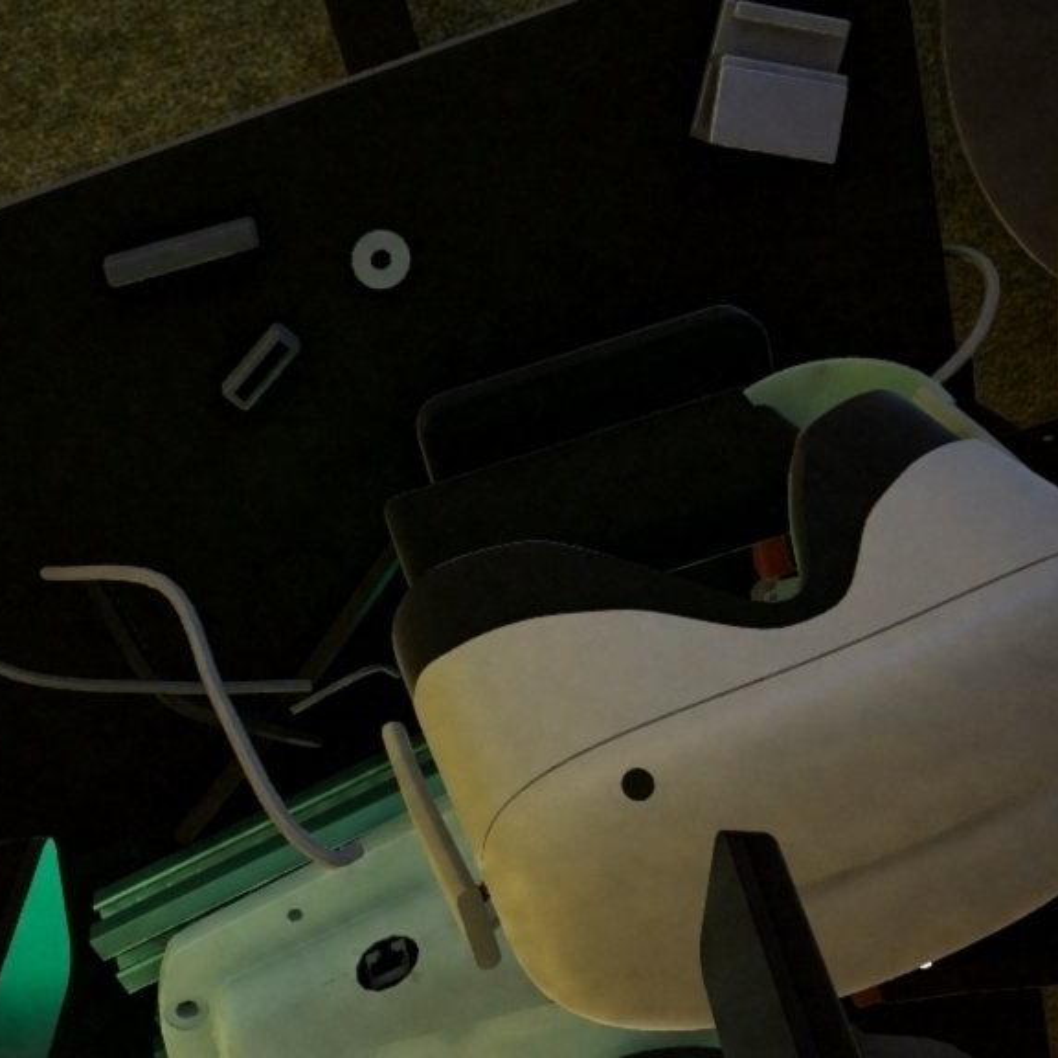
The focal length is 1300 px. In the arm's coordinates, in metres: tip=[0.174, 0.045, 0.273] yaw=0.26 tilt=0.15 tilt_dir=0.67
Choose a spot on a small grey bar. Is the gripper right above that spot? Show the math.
Small grey bar: pixel (215, 241)
Spot straight below the gripper: (260, 290)
Error right in the image ≈ -0.014 m
Error up in the image ≈ 0.018 m
Image right, in the arm's axes = (cos(yaw), sin(yaw)) = (cos(0.26), sin(0.26)) = (0.966, 0.257)
Image up, in the arm's axes = (-sin(yaw), cos(yaw)) = (-0.257, 0.966)
Move = error right × image right + error up × image up = -0.014 × (0.966, 0.257) + 0.018 × (-0.257, 0.966) = (-0.018, 0.014) m
Goal = tip + move = (0.174, 0.045) + (-0.018, 0.014) = (0.156, 0.059) m
Length of the move = √((-0.018)² + 0.014²) = 0.023 m
Lined up (within 0.02 m)? 0.023 ≥ 0.02, so no
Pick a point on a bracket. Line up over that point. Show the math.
Bracket: pixel (768, 94)
Spot straight below the gripper: (260, 290)
Error right in the image ≈ 0.159 m
Error up in the image ≈ 0.061 m
Image right, in the arm's axes = (cos(yaw), sin(yaw)) = (cos(0.26), sin(0.26)) = (0.966, 0.257)
Image up, in the arm's axes = (-sin(yaw), cos(yaw)) = (-0.257, 0.966)
Move = error right × image right + error up × image up = 0.159 × (0.966, 0.257) + 0.061 × (-0.257, 0.966) = (0.138, 0.100) m
Goal = tip + move = (0.174, 0.045) + (0.138, 0.100) = (0.312, 0.145) m
Length of the move = √(0.138² + 0.100²) = 0.170 m
Lined up already (within 0.02 m)? 0.170 ≥ 0.02, so no
